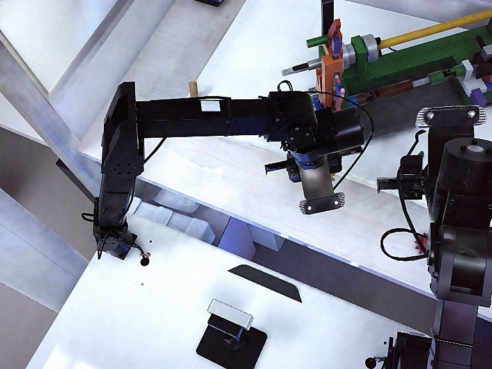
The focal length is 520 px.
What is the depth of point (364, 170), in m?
1.03
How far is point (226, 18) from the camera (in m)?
1.34
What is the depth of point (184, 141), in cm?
119.2
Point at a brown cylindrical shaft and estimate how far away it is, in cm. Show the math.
Location: (396, 87)
Edge pixels: (356, 100), (413, 84)
Apparent size = √((413 − 356)² + (100 − 84)²) = 59 px
True size ≈ 10.9 cm
Depth = focal length × true size ÷ apparent size = 520 × 10.9 ÷ 59 = 96.1 cm
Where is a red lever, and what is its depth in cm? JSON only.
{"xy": [337, 23], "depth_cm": 80.6}
